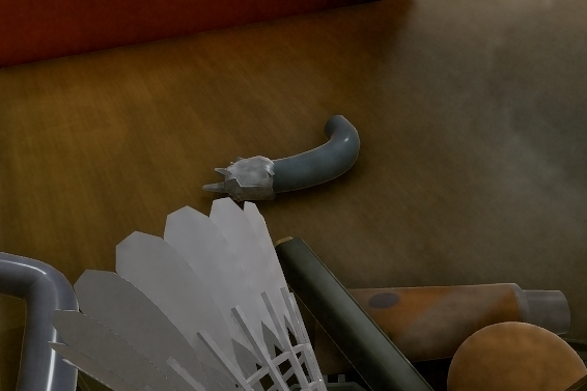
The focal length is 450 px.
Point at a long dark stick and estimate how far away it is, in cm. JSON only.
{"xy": [300, 267], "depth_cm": 15.0}
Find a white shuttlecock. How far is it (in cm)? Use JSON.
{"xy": [208, 336], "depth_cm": 9.7}
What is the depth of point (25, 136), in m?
0.223
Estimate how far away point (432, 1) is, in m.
0.381
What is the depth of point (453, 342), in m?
0.143
